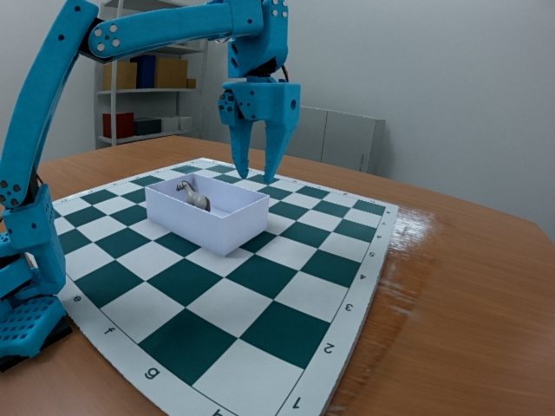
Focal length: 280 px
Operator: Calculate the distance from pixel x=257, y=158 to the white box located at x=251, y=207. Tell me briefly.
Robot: roughly 474 mm
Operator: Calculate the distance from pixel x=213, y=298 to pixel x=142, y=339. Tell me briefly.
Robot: roughly 77 mm
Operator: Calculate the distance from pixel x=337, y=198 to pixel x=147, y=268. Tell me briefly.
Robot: roughly 367 mm
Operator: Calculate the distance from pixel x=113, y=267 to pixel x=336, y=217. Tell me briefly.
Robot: roughly 330 mm
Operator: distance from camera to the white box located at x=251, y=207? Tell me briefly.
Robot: 330 mm from the camera.
